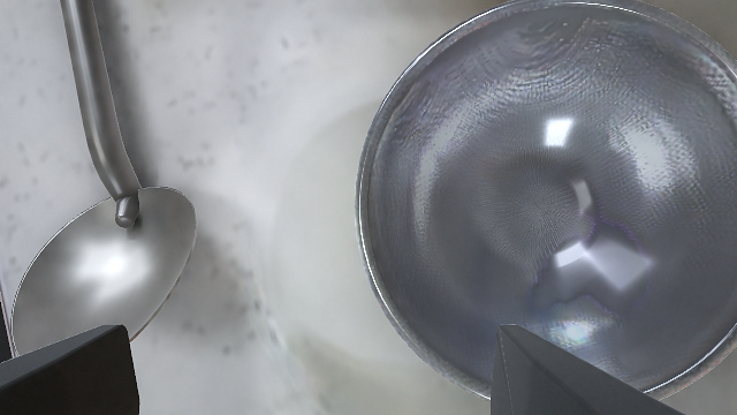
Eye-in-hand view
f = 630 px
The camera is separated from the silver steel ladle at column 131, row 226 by 30.4 centimeters.
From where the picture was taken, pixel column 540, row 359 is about 6.4 centimeters away.
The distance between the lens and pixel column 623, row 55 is 24.2 centimeters.
